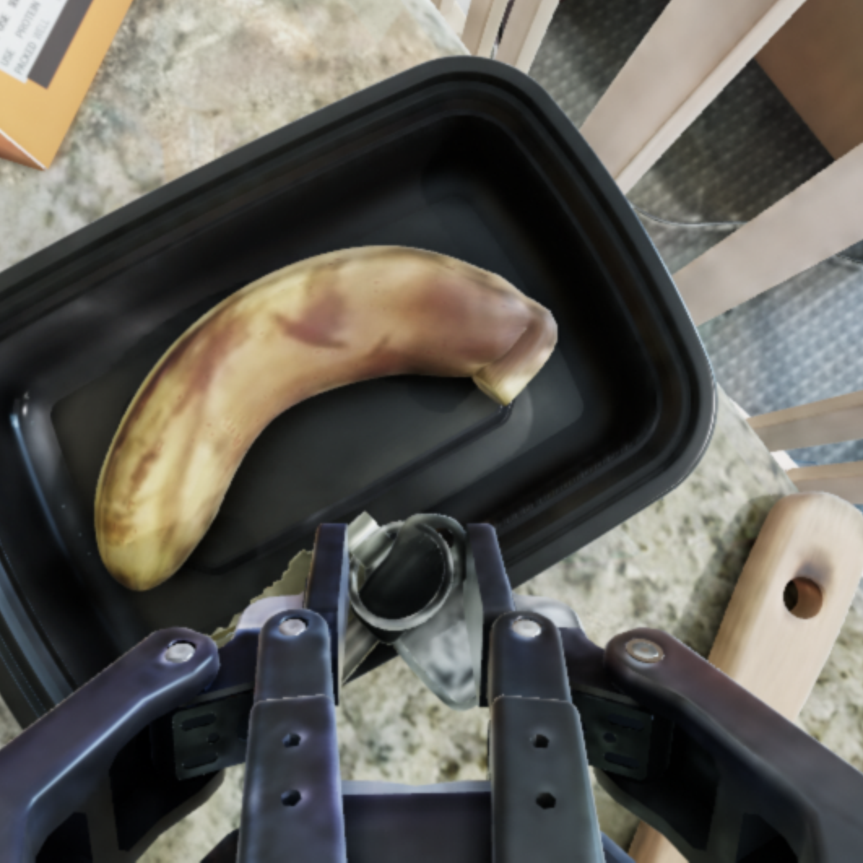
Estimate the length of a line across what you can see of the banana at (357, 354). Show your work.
True size: about 13.9 cm
Endpoints: (96, 489), (504, 279)
Apparent size = sqrt((504 - 96)^2 + (489 - 279)^2) = 459 px
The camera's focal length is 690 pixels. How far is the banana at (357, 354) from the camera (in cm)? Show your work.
Distance from the camera = focal length * true size / apparent size = 690 * 13.9 / 459 = 20.9 cm
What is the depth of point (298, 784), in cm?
8.4
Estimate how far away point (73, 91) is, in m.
0.253
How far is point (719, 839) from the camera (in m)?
0.100
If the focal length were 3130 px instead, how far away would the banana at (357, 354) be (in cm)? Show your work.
Distance from the camera = focal length * true size / apparent size = 3130 * 13.9 / 459 = 94.8 cm
